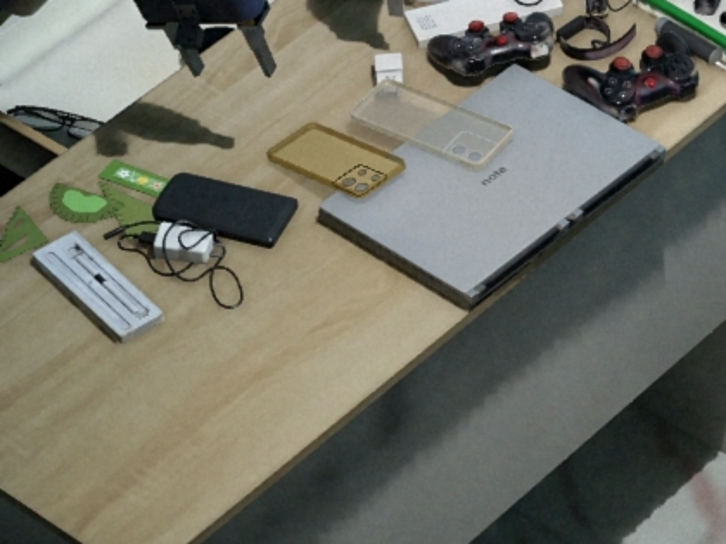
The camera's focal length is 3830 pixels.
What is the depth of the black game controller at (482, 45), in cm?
459.0
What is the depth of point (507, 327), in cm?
445.9
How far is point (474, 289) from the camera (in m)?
4.291
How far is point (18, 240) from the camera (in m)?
4.411
